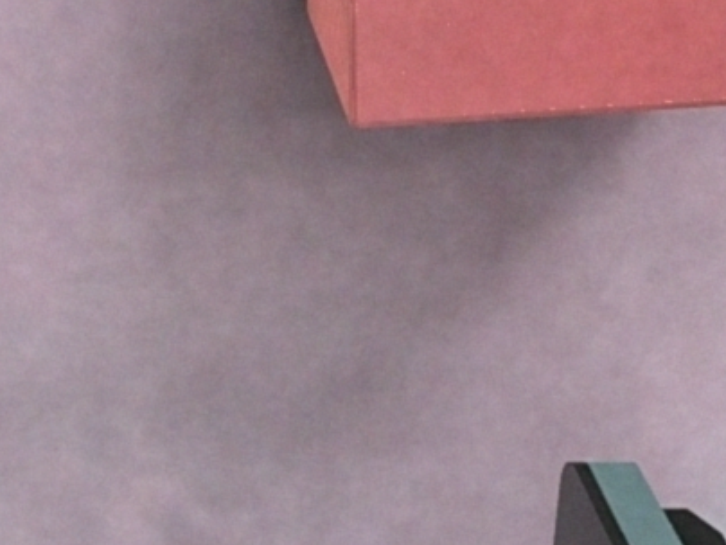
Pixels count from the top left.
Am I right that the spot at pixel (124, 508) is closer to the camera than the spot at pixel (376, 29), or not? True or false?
False
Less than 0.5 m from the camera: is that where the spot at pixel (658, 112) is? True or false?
True
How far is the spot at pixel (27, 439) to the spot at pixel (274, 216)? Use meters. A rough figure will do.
0.06
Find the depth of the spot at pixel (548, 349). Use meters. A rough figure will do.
0.28
